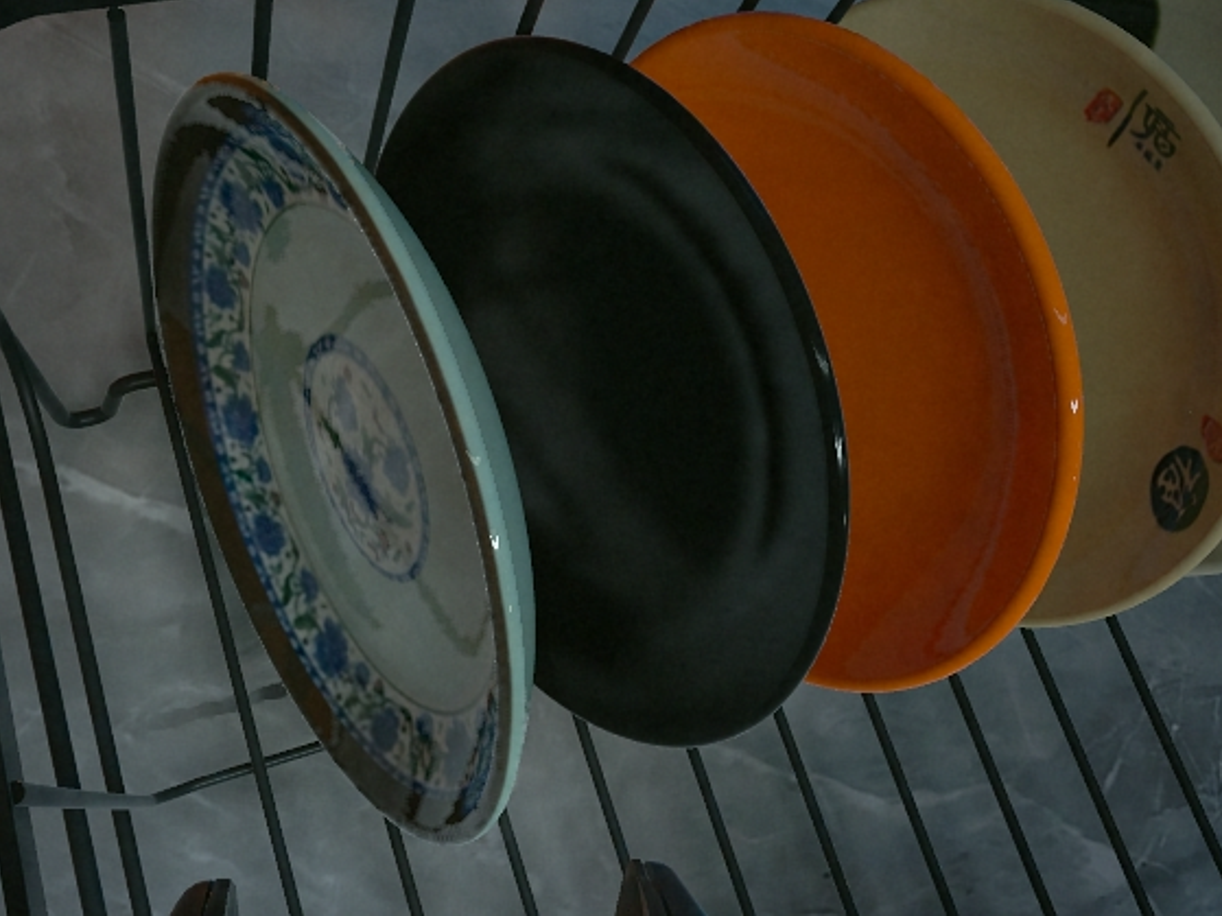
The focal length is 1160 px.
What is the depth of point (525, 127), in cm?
23.4
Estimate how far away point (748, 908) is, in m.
0.28
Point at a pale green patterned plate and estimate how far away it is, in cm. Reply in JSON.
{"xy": [409, 698], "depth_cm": 24.5}
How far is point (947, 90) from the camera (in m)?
0.27
